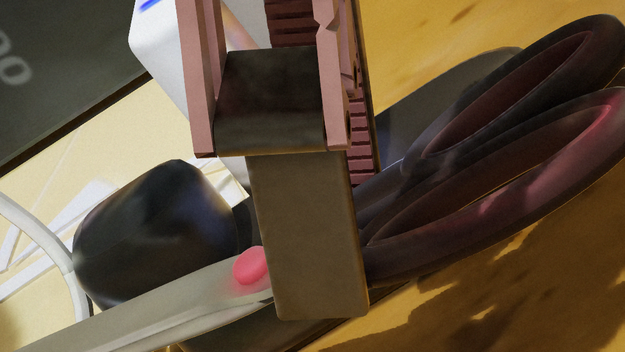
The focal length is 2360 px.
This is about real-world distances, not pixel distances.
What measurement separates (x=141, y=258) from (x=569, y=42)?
132mm

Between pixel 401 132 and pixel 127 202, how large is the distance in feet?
0.247

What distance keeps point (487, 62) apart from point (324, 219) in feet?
0.429

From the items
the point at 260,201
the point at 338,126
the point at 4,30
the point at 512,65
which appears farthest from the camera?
the point at 4,30

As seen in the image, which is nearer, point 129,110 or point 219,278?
point 219,278

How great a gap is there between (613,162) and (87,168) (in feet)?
0.987

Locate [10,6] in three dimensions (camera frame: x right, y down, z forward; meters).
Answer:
(-0.101, -0.056, 0.786)

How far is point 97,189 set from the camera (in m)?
0.757

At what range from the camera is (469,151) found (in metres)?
0.538

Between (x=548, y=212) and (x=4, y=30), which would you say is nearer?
(x=548, y=212)

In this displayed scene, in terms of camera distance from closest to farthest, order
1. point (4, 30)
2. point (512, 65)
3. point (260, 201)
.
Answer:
point (260, 201)
point (512, 65)
point (4, 30)

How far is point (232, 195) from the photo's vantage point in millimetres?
699

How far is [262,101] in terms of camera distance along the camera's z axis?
0.476 m

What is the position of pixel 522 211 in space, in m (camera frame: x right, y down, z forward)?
(0.045, 0.008, 0.513)

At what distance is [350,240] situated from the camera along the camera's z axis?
515mm

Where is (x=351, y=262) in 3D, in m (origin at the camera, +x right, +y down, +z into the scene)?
(0.009, 0.019, 0.519)

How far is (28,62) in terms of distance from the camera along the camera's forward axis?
2.612 feet

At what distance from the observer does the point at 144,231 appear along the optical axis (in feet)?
2.008

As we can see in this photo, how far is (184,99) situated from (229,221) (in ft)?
0.167

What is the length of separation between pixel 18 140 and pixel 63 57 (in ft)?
0.117

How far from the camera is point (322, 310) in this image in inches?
20.82

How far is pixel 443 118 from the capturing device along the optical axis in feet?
1.824

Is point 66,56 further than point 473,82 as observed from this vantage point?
Yes
